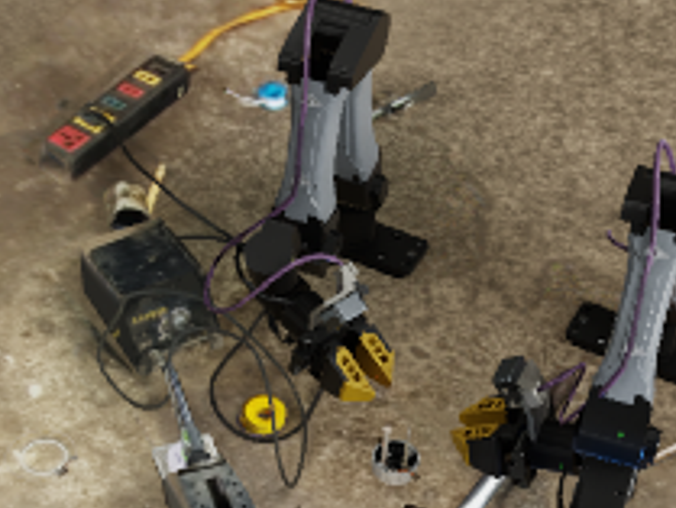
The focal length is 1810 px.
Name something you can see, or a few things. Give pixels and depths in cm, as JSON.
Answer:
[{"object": "black power strip", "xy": [92, 140], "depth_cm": 244.1}]

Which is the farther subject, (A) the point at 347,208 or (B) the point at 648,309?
(A) the point at 347,208

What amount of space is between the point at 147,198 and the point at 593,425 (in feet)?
2.68

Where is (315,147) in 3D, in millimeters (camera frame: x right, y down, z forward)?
(-26, -121, 2052)

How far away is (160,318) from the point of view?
2168mm

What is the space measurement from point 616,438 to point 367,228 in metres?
0.60

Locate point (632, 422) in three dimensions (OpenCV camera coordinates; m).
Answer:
(0.297, 0.170, 1.822)

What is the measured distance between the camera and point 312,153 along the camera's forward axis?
2.06 meters

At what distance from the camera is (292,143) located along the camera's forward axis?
206.0 centimetres

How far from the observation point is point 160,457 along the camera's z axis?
2.08 metres

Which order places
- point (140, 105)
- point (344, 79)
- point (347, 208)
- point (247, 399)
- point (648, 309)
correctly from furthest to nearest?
point (140, 105), point (347, 208), point (247, 399), point (344, 79), point (648, 309)

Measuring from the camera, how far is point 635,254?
1824mm

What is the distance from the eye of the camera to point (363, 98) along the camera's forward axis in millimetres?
2138

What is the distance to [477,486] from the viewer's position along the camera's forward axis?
2.03 metres

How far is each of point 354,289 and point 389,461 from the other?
0.678ft

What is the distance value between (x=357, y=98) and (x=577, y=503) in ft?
1.80

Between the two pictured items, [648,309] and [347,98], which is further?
[347,98]

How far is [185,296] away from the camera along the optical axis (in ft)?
7.03
